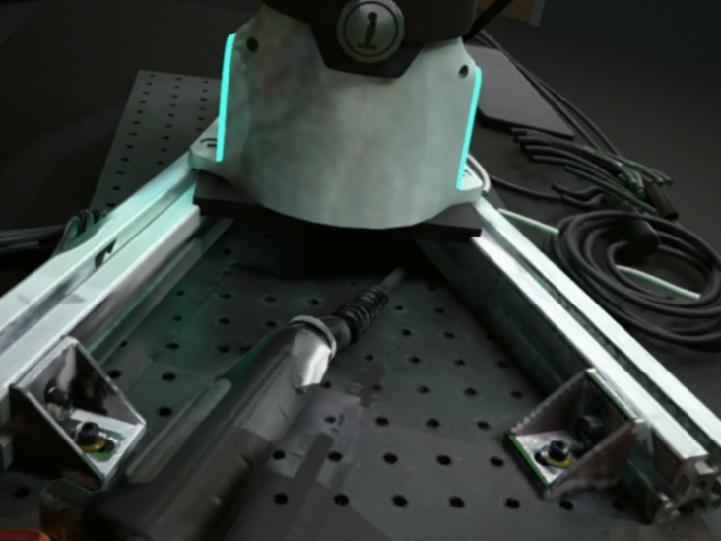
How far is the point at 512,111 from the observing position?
2.802 ft

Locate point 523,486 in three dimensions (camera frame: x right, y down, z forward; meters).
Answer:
(0.073, 0.097, 0.363)

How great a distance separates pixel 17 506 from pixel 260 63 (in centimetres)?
26.0

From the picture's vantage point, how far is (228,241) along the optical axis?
1.683 feet

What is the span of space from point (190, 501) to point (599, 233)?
414 millimetres

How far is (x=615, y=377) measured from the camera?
0.379 m

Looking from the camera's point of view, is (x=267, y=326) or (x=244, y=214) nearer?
(x=267, y=326)

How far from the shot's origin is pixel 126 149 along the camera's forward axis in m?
0.611

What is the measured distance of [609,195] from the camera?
2.307ft

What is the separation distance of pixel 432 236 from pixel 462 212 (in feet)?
0.098

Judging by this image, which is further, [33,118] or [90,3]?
[90,3]

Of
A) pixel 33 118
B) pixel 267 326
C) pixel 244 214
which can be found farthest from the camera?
pixel 33 118

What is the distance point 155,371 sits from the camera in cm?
39.0

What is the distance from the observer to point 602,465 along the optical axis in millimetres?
359

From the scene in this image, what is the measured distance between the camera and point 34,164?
1.943 ft

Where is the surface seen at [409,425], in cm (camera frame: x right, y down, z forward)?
(2.3, 7.4, 38.7)

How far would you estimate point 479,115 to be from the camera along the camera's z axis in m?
0.840

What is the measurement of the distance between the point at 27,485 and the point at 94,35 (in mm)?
687

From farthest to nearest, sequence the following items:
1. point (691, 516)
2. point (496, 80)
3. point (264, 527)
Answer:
point (496, 80)
point (691, 516)
point (264, 527)

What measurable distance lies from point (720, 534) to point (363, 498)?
6.75 inches

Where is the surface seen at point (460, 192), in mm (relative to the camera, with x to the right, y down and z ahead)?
(63, -49, 508)

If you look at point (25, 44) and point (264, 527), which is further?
point (25, 44)

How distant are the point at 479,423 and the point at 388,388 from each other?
0.048m
